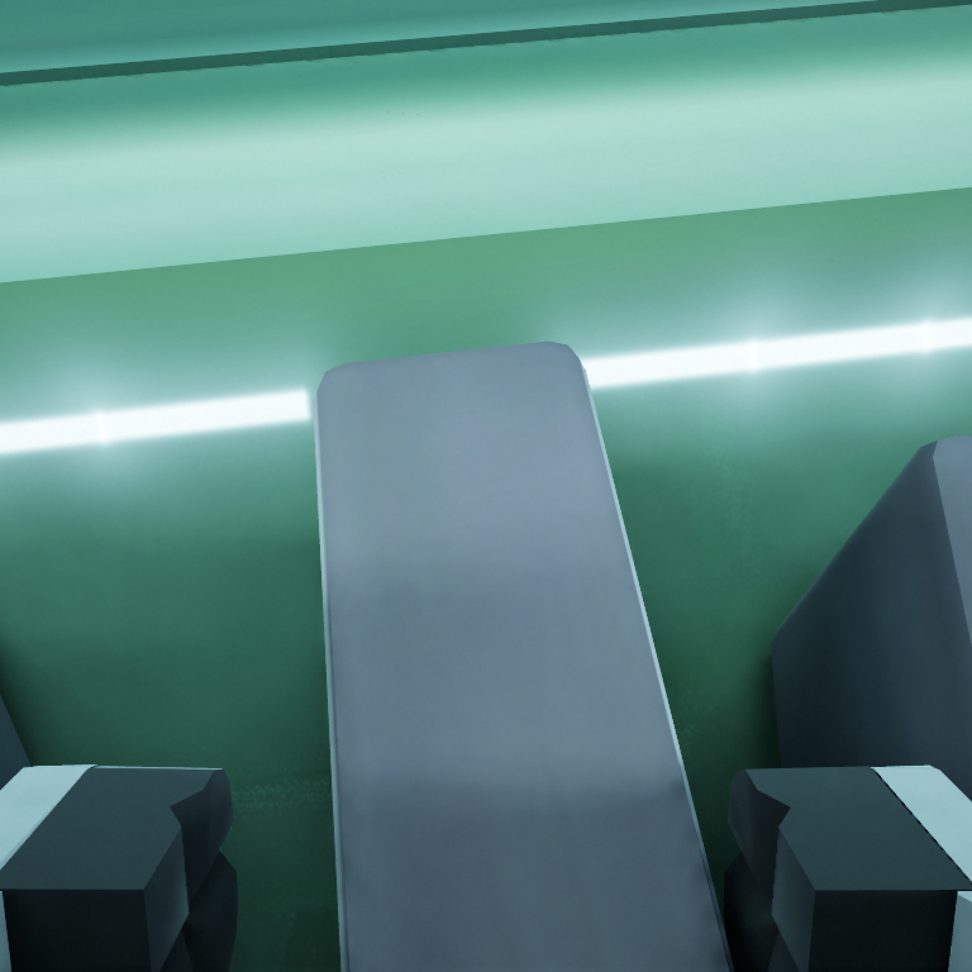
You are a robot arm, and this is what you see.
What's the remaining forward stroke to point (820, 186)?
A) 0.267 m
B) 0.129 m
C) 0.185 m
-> B) 0.129 m
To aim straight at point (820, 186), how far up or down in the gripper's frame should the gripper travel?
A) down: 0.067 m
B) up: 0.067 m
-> B) up: 0.067 m
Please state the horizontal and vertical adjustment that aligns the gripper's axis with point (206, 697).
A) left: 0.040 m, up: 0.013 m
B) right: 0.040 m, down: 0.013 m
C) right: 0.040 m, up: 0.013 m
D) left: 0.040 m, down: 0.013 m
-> D) left: 0.040 m, down: 0.013 m
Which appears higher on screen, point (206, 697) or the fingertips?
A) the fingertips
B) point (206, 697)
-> B) point (206, 697)
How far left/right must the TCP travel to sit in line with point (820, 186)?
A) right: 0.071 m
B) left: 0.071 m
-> A) right: 0.071 m
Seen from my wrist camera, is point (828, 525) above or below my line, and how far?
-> up: 0.008 m
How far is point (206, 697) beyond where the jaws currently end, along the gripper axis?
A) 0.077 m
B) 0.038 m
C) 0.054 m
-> C) 0.054 m
